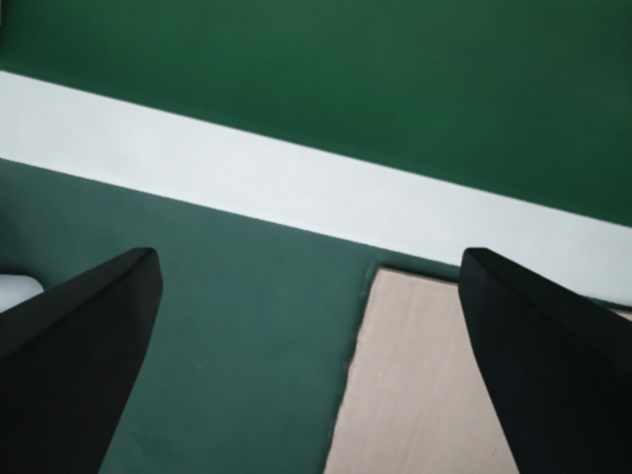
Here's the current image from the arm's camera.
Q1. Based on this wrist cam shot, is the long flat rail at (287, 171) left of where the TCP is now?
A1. yes

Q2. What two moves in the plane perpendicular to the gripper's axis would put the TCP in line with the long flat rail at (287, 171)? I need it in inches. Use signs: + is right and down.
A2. -0.5, 1.0

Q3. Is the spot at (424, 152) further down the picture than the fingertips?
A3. no

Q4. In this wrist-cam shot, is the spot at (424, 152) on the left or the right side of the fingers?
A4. right

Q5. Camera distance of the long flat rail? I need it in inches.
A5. 8.7

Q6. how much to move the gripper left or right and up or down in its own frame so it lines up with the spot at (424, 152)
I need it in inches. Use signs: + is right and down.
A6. 2.0, 0.7

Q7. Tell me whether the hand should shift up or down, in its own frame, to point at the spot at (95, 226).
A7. down

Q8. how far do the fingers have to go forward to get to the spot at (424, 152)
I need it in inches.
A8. 5.2

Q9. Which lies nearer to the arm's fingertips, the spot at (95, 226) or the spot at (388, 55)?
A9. spot at (388, 55)

